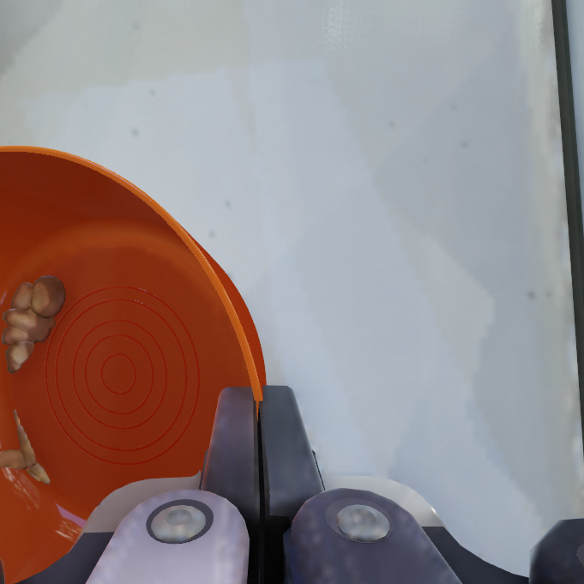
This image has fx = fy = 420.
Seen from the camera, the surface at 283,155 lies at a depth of 4.8 in.
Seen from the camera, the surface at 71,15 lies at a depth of 5.1 in.
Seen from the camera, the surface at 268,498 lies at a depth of 1.9 in.
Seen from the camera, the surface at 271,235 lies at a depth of 4.9 in.
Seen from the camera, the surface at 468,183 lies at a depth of 4.6 in.
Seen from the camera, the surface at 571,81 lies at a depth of 4.6 in.
